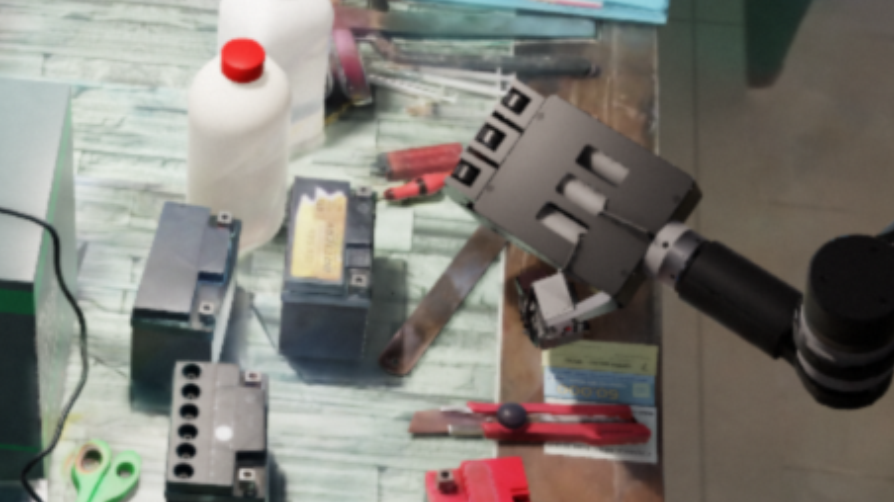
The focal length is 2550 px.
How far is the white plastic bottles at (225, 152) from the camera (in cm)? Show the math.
Real size ≈ 8.0 cm
Edges: (188, 151), (288, 155)
Apparent size = √((288 - 188)² + (155 - 151)²) = 100 px
Depth = focal length · real size / apparent size = 2550 · 8.0 / 100 = 204.0 cm
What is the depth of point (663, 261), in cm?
184.7
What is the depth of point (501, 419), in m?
1.956
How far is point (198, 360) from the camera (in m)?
1.963
